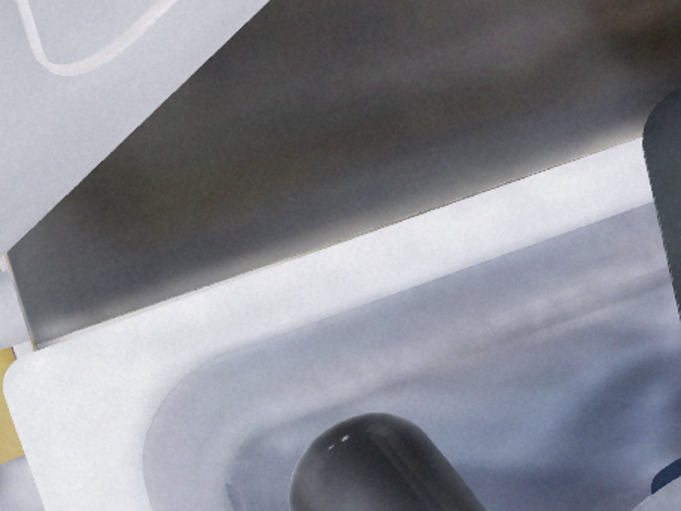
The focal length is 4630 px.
Question: Report the depth value at the surface at 499,499. Report lengths in cm.
Answer: ~92.2 cm.

Question: Is the surface at 15,465 nearer than 40 cm to the camera or not?
Answer: No.

Question: Please give distance of the surface at 339,464 from the surface at 169,6. Report lengths in cm.
Answer: ~20.1 cm.

